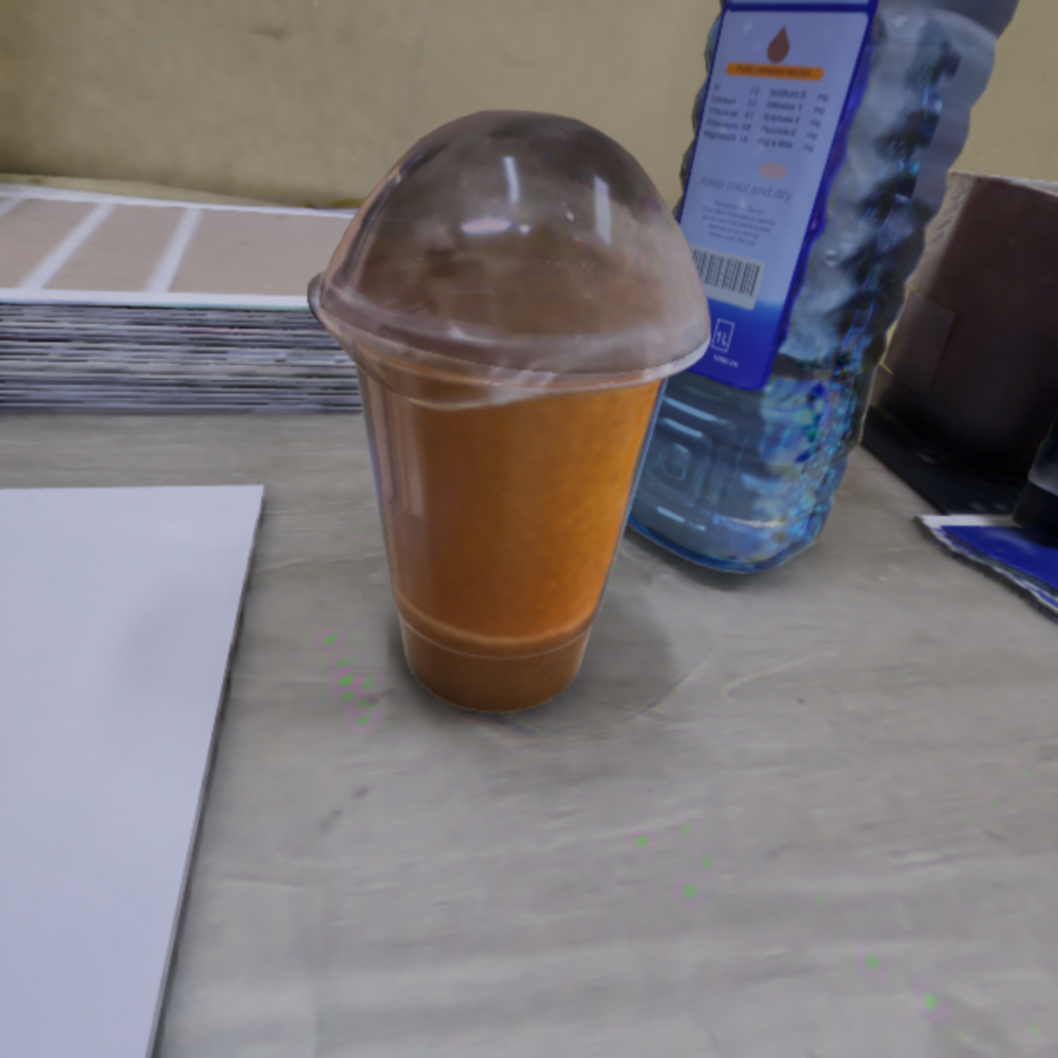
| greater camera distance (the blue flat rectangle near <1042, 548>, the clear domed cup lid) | The blue flat rectangle. |
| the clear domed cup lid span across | 7.5 cm. |
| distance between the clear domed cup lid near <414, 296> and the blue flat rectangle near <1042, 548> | 30.2 cm. |
